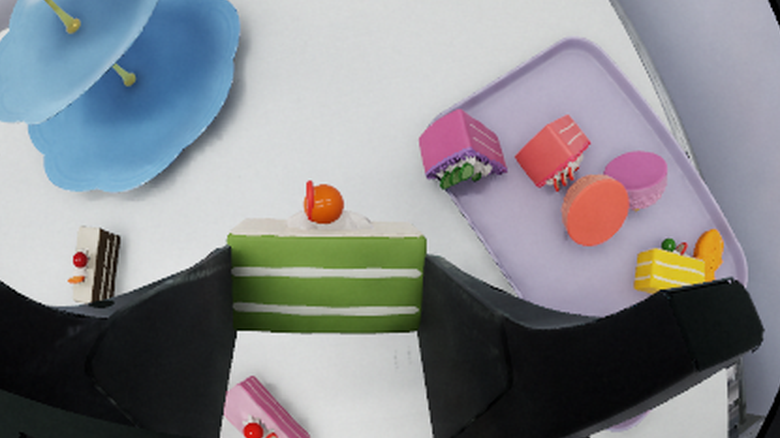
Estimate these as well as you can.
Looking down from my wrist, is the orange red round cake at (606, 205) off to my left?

No.

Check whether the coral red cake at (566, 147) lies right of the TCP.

Yes.

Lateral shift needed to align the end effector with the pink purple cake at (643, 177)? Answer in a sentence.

It comes to 9.5 inches to the right.

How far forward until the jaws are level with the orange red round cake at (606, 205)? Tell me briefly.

Approximately 3.2 inches.

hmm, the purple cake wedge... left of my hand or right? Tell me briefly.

Right!

